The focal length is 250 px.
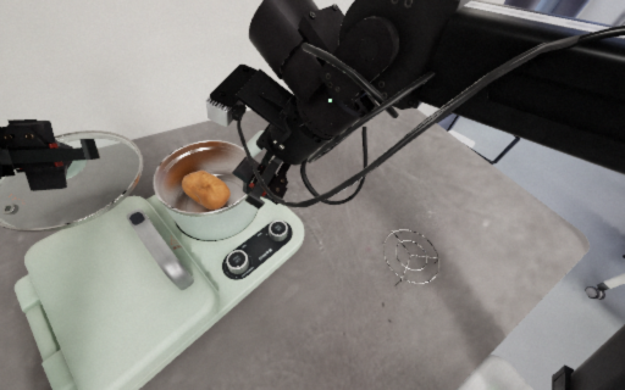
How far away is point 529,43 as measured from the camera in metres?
0.113

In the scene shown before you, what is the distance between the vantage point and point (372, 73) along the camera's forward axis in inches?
6.17

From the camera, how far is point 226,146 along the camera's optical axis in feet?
1.498

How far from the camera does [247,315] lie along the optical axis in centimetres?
41.5

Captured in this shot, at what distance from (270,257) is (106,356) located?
0.751ft

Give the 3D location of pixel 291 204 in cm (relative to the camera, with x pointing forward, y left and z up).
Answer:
(15.2, 1.3, -0.6)

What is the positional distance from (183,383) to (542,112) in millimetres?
488

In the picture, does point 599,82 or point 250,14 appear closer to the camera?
point 599,82

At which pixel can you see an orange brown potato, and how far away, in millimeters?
(216,190), 429 millimeters

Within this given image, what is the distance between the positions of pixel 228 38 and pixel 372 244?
0.571 metres

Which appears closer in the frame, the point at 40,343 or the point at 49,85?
the point at 40,343

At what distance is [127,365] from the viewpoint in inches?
11.41

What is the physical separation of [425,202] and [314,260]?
0.313m

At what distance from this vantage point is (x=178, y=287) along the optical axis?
33.6 centimetres

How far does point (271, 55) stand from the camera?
0.207 m

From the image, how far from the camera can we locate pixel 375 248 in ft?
1.689

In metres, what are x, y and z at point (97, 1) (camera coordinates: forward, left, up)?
(0.428, 0.371, 0.333)
